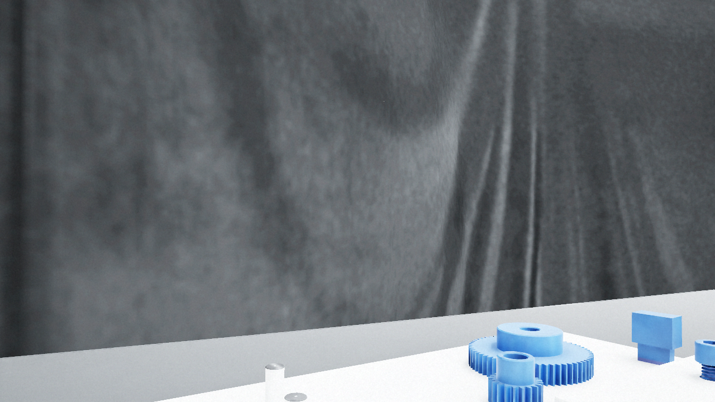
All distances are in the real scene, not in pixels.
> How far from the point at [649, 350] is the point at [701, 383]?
approximately 0.083 m
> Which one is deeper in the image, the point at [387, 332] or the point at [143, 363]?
the point at [387, 332]
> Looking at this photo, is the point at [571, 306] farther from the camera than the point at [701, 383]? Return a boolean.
true
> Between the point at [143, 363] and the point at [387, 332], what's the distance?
approximately 0.172 m
